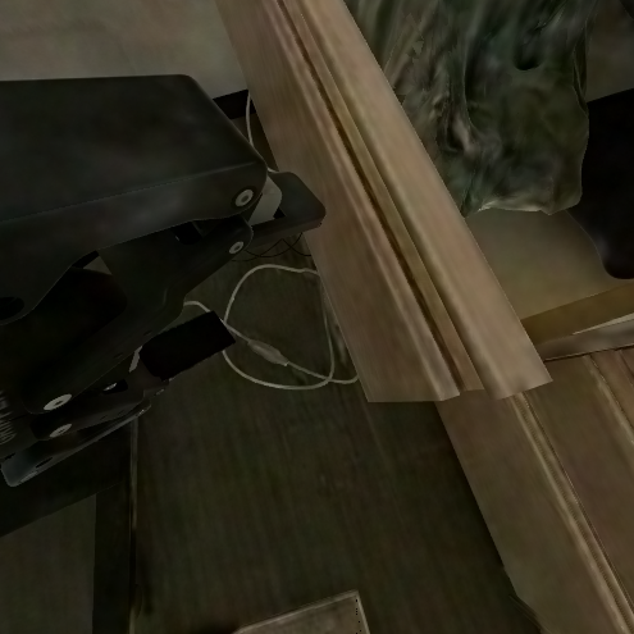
which one closer to camera, the surface at (92, 292) or the surface at (434, 587)?
The surface at (92, 292).

Depth comparison between the surface at (375, 9) and the white power cable at (273, 352): which is farther?
The white power cable at (273, 352).

Going by depth from the camera, is the surface at (252, 360) the nearer one relative to the surface at (384, 58)?
No.

